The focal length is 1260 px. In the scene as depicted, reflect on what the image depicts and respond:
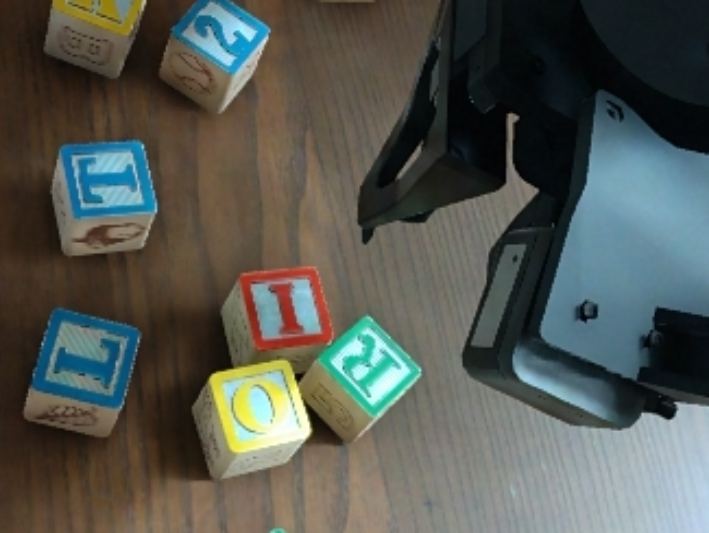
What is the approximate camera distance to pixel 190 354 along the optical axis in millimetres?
472

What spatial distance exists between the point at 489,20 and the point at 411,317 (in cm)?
20.7

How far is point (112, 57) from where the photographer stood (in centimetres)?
50.2

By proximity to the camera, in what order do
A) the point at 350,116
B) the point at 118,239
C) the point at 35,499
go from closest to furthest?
the point at 35,499, the point at 118,239, the point at 350,116

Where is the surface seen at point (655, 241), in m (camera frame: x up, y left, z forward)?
(0.006, -0.073, 0.302)

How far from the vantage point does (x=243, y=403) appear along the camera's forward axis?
43.7cm

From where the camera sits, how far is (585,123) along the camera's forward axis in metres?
0.308

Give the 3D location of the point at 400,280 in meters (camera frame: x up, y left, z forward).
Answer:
(-0.006, -0.019, 0.514)

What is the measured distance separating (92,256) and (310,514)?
0.125 m

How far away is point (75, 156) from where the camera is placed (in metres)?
0.460

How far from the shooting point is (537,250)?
29.8cm

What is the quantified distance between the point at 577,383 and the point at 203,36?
0.259 meters

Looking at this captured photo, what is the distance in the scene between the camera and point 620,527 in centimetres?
49.5

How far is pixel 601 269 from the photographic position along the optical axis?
295mm

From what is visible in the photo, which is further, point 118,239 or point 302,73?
point 302,73

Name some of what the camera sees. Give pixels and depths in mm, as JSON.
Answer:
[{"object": "block", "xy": [260, 427], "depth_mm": 435}]

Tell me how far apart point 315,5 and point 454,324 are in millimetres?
159

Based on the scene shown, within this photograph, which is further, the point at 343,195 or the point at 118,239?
the point at 343,195
